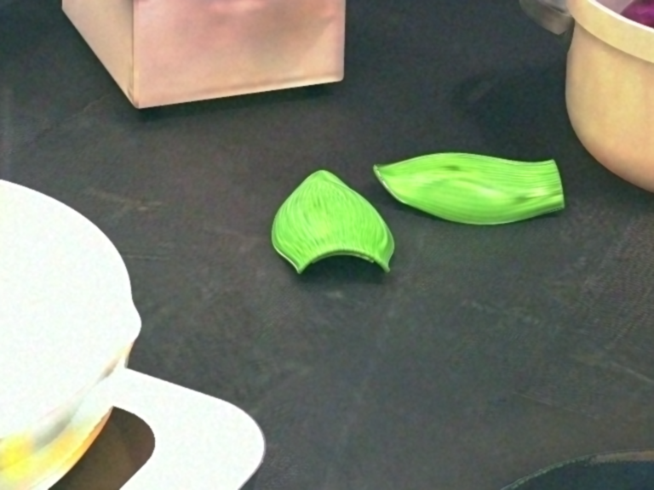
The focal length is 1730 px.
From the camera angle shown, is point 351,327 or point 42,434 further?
point 351,327

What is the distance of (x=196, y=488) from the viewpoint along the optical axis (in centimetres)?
34.1

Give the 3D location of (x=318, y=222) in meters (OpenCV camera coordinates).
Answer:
(-0.003, -0.006, 0.487)

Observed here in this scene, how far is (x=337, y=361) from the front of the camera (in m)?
0.444

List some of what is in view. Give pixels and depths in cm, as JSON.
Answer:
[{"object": "husk leaf", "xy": [301, 226], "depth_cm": 48.8}]

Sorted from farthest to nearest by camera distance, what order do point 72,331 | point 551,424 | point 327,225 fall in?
point 327,225 → point 551,424 → point 72,331

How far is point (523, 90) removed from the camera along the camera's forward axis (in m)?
0.594

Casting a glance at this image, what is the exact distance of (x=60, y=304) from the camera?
1.238 feet

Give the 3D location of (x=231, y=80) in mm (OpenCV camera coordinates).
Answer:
(-31, -54, 564)

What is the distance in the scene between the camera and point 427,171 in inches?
20.26

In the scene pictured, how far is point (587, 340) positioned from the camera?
457 mm

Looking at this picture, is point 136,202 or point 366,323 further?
point 136,202

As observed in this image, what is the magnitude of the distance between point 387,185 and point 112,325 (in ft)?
0.595

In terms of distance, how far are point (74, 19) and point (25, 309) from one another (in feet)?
0.825

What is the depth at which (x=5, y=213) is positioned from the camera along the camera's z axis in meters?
0.384

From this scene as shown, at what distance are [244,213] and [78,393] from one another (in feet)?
0.648

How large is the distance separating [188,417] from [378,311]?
0.372ft

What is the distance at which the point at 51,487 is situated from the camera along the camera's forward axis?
0.340m
